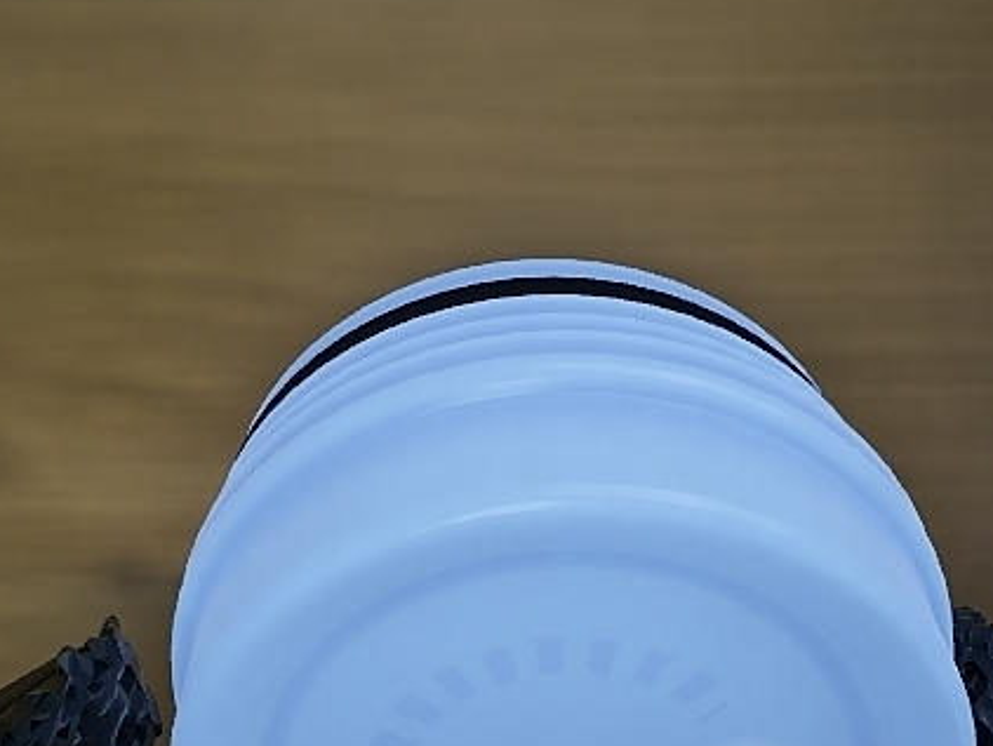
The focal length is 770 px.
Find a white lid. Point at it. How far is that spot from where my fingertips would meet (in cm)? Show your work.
Where the fingertips would meet: pixel (548, 671), depth ~ 8.9 cm
White lid: pixel (511, 577), depth ~ 6.3 cm
Ahead = object depth - fingertip depth = 6.3 - 8.9 = -2.6 cm
Right of the fingertips ~ -0.5 cm
Down from the fingertips ~ -1.9 cm
Straight-line distance = sqrt(ahead**2 + right**2 + down**2) = sqrt((-2.6)**2 + (-0.5)**2 + (-1.9)**2) = 3.3 cm
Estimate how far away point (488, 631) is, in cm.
6.5
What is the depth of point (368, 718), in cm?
6.9
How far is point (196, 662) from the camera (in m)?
0.064
